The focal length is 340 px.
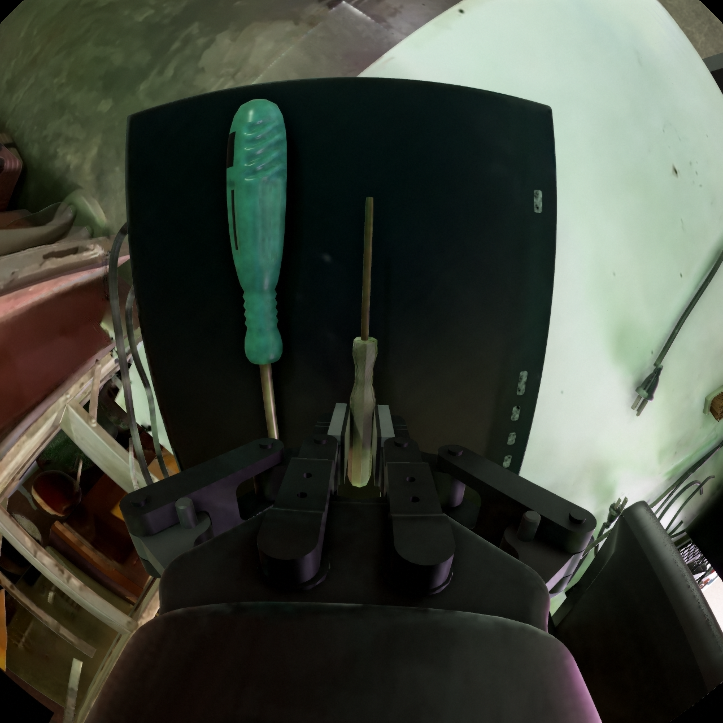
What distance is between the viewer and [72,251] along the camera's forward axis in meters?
0.706

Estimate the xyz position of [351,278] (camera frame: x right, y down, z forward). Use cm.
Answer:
(-0.5, -4.0, 16.1)

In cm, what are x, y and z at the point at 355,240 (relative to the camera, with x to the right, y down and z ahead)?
(-0.3, -5.7, 15.4)

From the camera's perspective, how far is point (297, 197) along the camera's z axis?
0.482ft

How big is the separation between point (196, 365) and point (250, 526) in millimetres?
133

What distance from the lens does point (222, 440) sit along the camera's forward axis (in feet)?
0.651

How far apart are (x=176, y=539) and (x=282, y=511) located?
0.033 meters

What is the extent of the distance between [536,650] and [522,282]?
0.165 m

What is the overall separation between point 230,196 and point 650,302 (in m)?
0.363

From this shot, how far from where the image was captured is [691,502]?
0.362 meters

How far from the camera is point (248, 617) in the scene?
1.00 inches

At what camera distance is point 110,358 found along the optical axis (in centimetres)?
67.9

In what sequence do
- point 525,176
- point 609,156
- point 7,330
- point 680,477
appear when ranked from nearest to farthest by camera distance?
1. point 525,176
2. point 609,156
3. point 680,477
4. point 7,330

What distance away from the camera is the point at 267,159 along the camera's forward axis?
0.119 m

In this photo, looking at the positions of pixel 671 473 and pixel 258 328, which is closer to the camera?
pixel 258 328

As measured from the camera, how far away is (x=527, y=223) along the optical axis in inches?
5.79

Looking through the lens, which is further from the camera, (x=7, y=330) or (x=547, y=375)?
(x=7, y=330)
